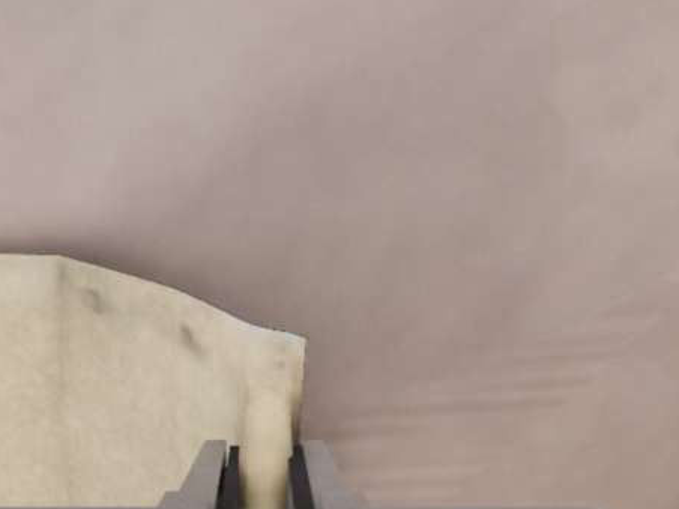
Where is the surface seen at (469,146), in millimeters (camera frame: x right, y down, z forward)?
(34, -29, 216)

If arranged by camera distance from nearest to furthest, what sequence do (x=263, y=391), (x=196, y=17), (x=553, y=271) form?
(x=263, y=391) < (x=196, y=17) < (x=553, y=271)

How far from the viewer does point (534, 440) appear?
23.8 cm

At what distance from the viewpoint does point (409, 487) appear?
0.237 meters

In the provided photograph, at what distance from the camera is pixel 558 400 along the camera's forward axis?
236 millimetres

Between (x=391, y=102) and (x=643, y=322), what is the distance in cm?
9.4

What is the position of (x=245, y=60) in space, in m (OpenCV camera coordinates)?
(-0.024, -0.050, 0.204)

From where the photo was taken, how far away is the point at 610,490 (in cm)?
24.5

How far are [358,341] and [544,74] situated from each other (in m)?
0.086

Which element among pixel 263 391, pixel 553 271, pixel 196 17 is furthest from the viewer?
pixel 553 271

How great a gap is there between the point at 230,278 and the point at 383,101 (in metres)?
0.062

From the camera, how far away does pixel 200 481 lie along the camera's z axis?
0.426ft

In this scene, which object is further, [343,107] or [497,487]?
[497,487]

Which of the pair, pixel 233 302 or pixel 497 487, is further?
pixel 497 487

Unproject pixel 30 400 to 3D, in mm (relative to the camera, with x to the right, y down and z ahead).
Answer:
(-83, 40, 213)

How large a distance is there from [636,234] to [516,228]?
3.3 centimetres

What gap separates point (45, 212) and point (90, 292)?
26 millimetres

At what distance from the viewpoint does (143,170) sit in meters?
0.207

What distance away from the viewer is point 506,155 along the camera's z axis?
0.218 m

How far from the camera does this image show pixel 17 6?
19.4 centimetres

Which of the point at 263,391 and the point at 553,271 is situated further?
the point at 553,271

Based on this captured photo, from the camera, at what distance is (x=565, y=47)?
213 millimetres

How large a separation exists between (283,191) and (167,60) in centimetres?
4.5
